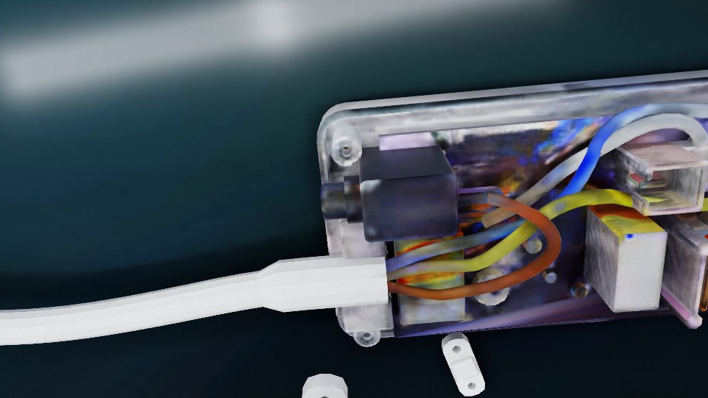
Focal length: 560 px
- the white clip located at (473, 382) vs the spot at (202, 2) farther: The white clip located at (473, 382)
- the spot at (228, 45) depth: 13.1 cm
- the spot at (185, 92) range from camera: 13.5 cm
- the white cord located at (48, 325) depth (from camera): 13.3 cm
